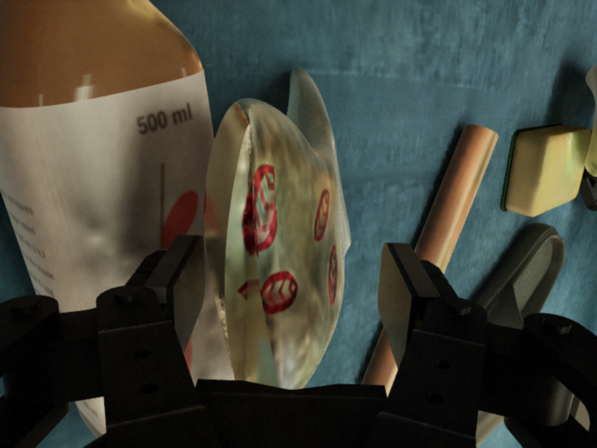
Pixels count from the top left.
The stick at (441, 244) lies at a distance from the yellow sponge at (561, 149) of about 17 cm.
The gold packet at (274, 172) lies at a distance from the surface at (419, 350) of about 6 cm.
The surface at (299, 395) lies at a distance from the surface at (89, 152) of about 9 cm.
